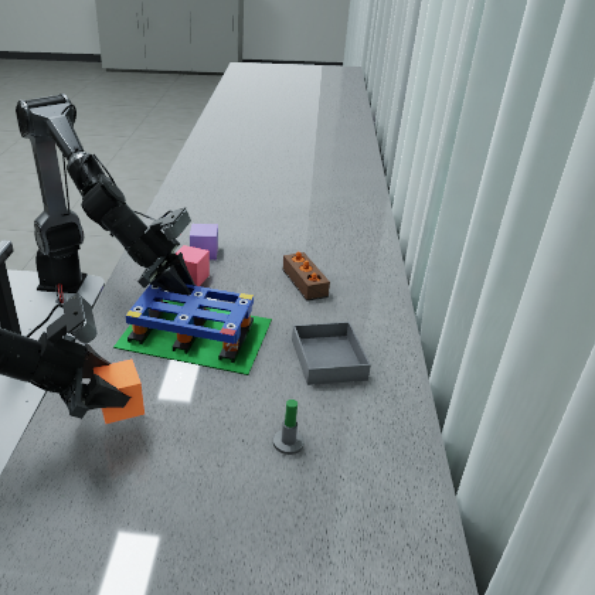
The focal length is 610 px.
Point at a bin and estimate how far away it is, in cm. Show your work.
Position in the image: (333, 349)
Edge pixels: (297, 355), (363, 350)
Span in pixels = √((363 - 297)² + (355 - 350)²) = 66 px
Physical span ≈ 11.3 cm
Distance from the camera = focal length · physical span / span in pixels = 610 · 11.3 / 66 = 104.4 cm
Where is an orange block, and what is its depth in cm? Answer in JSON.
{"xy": [121, 370], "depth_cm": 87.9}
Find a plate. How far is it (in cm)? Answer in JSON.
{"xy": [206, 352], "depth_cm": 107.2}
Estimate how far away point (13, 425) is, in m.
1.066
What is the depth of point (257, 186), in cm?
169.4
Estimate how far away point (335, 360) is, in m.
1.053
